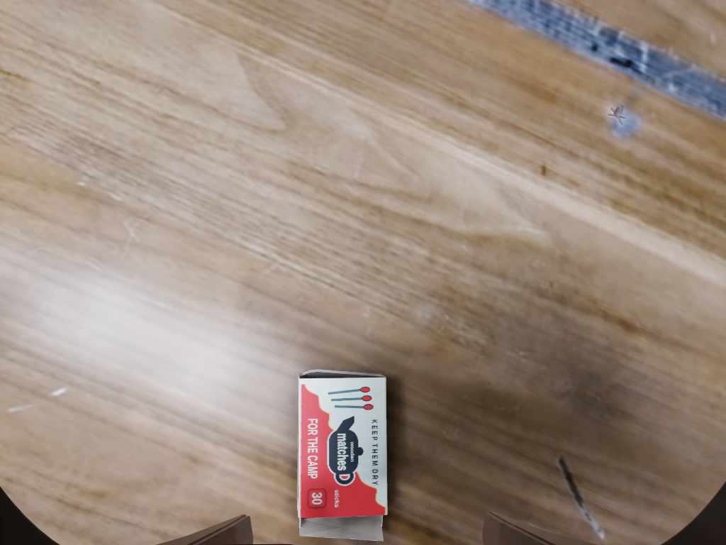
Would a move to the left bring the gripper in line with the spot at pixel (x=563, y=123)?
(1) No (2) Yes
(1)
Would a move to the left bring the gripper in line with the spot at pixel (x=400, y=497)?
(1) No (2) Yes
(1)
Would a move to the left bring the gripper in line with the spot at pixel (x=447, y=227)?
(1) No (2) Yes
(1)
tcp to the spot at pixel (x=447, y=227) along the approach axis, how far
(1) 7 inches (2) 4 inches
(2)
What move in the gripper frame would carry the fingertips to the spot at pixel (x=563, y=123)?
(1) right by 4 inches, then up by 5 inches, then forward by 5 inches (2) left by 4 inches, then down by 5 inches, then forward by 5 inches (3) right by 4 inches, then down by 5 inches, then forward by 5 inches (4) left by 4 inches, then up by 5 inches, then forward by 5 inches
(1)
